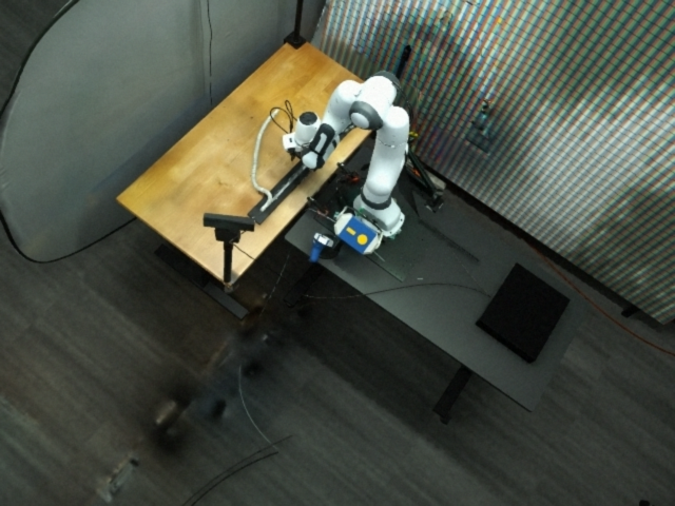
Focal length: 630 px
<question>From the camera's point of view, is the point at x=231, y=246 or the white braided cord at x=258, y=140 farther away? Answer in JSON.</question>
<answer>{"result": "white braided cord at x=258, y=140"}</answer>
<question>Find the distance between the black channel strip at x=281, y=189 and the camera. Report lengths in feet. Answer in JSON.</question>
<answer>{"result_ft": 8.8}</answer>
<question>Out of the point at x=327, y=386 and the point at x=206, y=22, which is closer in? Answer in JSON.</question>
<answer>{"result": "point at x=206, y=22"}</answer>
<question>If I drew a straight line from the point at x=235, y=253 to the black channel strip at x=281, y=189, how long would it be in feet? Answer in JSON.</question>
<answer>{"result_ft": 1.2}</answer>
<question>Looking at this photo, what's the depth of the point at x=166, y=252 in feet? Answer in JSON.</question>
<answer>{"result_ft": 10.6}</answer>
